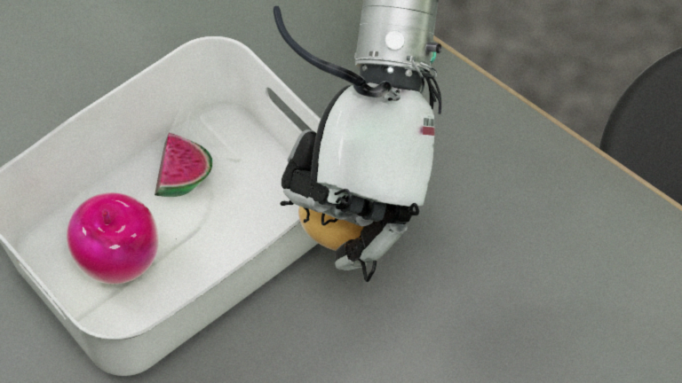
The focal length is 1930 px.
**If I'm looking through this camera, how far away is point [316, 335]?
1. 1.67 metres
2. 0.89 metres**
1. 1.67 metres

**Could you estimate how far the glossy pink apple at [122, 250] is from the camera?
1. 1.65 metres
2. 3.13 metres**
1. 1.65 metres

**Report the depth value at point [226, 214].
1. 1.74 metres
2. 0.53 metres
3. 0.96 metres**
1. 1.74 metres

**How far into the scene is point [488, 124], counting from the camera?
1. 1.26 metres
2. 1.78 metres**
2. 1.78 metres

